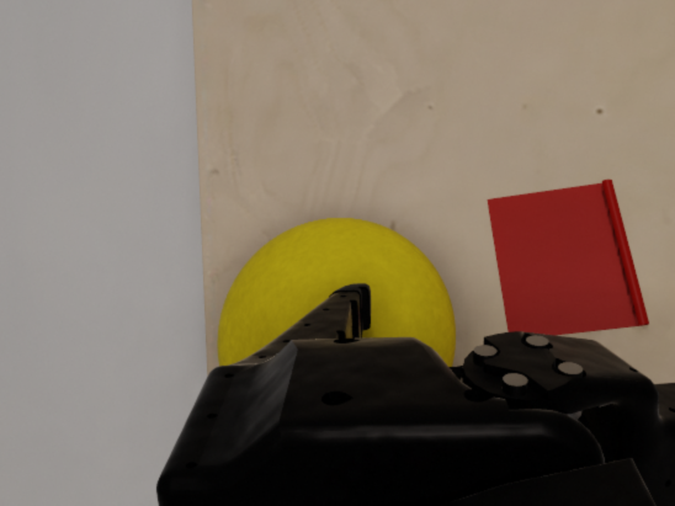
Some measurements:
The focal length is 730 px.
- How far ahead, along the approach direction, is the red square seen at (546,253) from the gripper fingers (centimeters)? Digits only.
= 4
- Would moving the gripper 2 cm in its pointing direction leave it still before the surface at (639,254)? Return a boolean.
= True
- The surface at (606,283): nearer than 20 cm to the end effector's fingertips? Return a boolean.
= True
- Where does the red square seen at (546,253) sit laterally compared with the fingertips (centimeters)? Digits only. Use signs: + is left.
= -4
- Gripper pointing at the surface at (639,254) with under 4.9 cm of offset from its axis? Return a boolean.
= False
